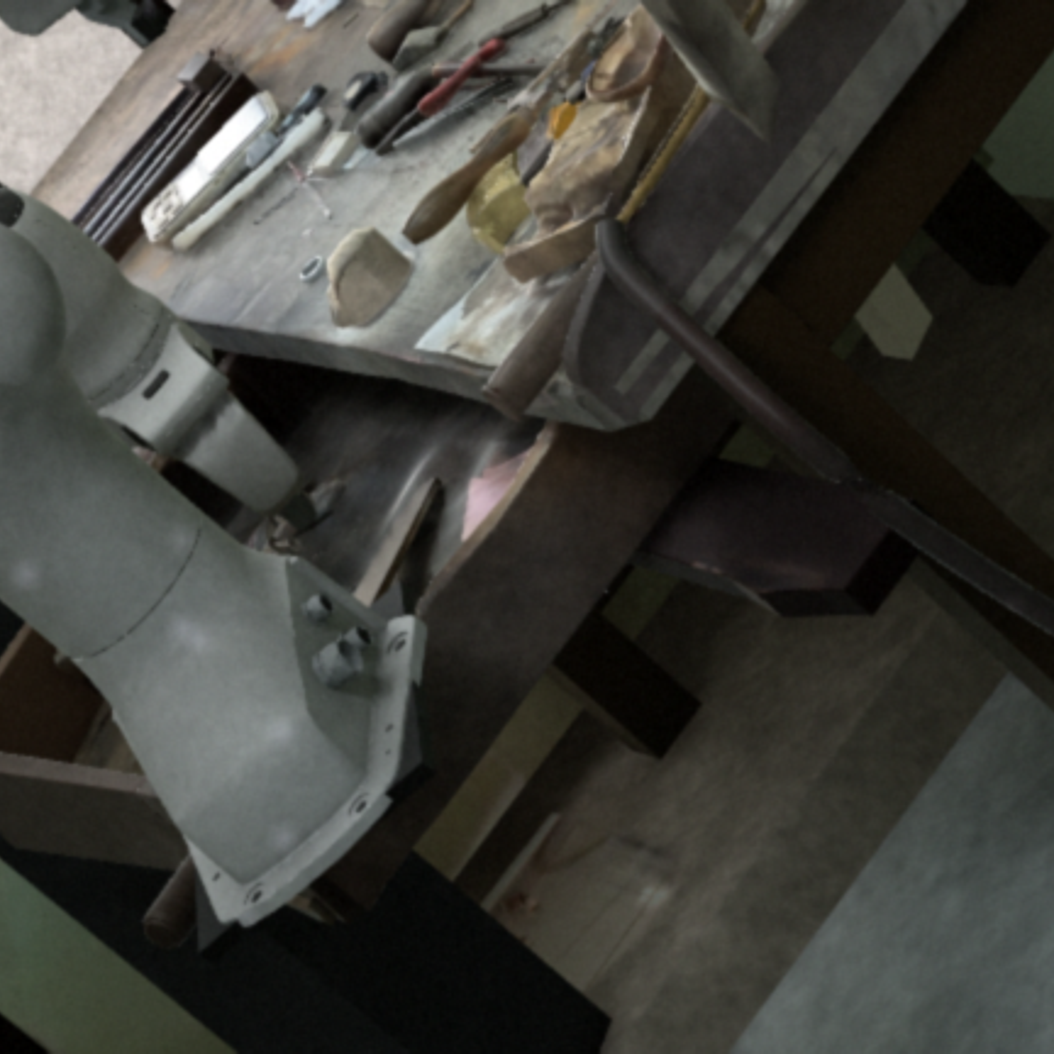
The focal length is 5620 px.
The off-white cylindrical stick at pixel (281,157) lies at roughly 12.5 feet from the camera.
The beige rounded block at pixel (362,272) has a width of 0.2 feet.
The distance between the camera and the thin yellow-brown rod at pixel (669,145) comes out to 10.5 feet.
